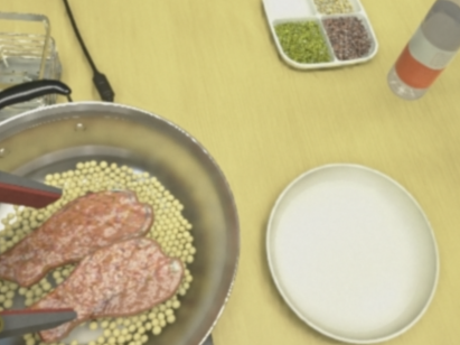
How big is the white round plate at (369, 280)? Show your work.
Real span ≈ 21.0 cm
Edge pixels: (352, 163), (352, 342)
Span in pixels = 342 - 163 = 179 px
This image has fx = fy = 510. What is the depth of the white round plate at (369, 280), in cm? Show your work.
Distance from the camera = focal length · real span / span in pixels = 510 · 21.0 / 179 = 59.8 cm
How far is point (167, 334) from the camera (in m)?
0.475
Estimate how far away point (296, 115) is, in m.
0.712
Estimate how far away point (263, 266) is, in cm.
59.4
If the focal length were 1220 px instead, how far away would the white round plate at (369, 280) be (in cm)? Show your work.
Distance from the camera = focal length · real span / span in pixels = 1220 · 21.0 / 179 = 143.1 cm
